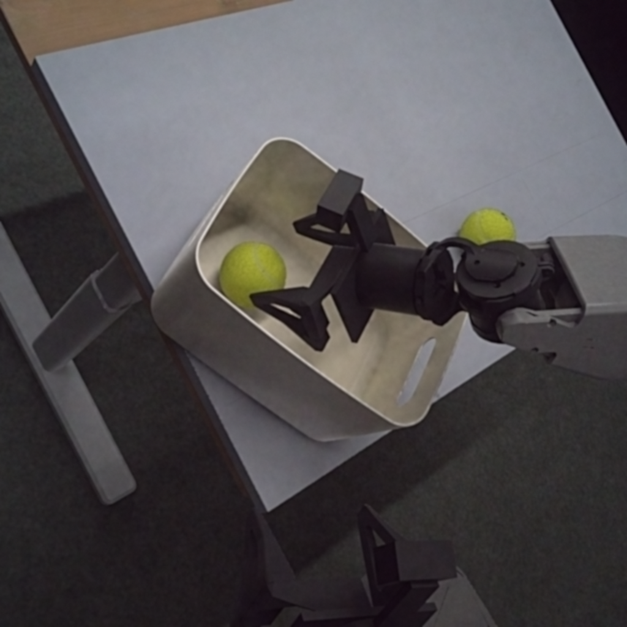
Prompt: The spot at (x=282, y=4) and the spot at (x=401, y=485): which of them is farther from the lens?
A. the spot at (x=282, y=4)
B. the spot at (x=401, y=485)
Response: B

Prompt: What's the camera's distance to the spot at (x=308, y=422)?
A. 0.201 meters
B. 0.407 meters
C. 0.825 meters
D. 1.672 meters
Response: C

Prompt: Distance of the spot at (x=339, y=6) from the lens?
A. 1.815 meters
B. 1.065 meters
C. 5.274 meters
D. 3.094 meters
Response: B

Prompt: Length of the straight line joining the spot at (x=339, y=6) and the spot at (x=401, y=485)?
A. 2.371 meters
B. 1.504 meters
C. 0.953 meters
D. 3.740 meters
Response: C

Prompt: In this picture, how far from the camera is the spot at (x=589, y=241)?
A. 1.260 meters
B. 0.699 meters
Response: B

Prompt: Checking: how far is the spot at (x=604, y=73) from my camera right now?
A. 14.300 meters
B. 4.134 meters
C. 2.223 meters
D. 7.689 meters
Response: C

